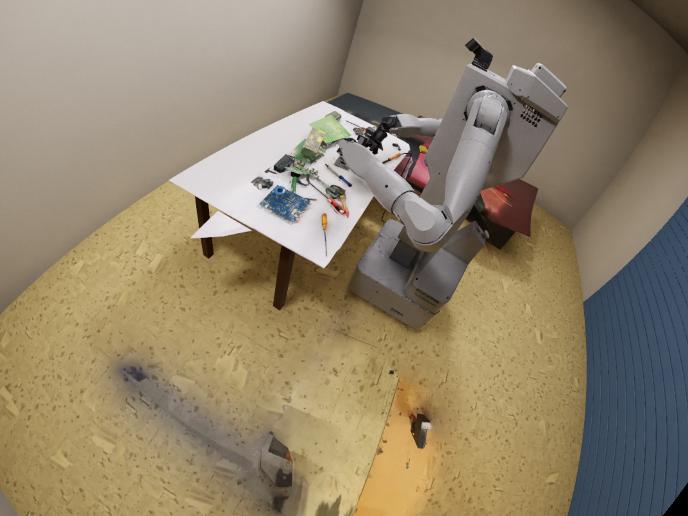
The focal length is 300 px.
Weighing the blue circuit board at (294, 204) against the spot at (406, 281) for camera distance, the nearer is the blue circuit board at (294, 204).
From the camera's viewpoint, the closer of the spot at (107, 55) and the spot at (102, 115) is the spot at (107, 55).
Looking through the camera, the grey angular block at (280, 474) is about 1.00 meters away.
